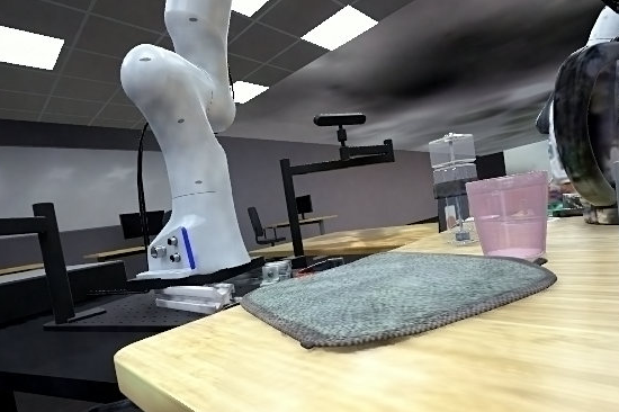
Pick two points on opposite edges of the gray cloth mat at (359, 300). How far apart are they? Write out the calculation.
Physical size: about 23.1 cm
Opposite edges: (259, 318), (544, 267)
Size in the image = sqrt((544 - 259)^2 + (318 - 267)^2) = 290 px
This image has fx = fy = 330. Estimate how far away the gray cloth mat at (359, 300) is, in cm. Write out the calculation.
Depth = focal length * physical size / size in the image = 330 * 23.1 / 290 = 26.3 cm
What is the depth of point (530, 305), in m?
0.200
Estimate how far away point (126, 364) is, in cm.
20.6
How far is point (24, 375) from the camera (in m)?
0.412
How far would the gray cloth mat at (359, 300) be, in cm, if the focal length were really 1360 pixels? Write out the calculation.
Depth = focal length * physical size / size in the image = 1360 * 23.1 / 290 = 108.3 cm
